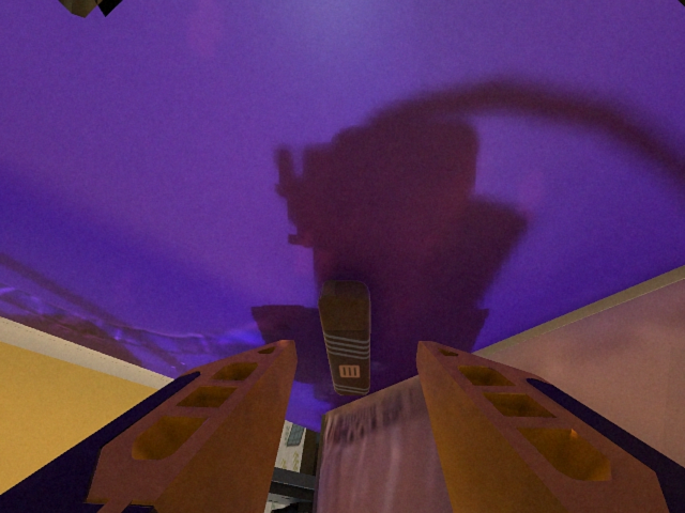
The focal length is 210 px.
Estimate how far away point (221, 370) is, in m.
0.07
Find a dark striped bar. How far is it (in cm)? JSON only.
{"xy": [340, 301], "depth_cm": 7.9}
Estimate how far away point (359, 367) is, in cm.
10.3
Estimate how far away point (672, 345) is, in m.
0.07
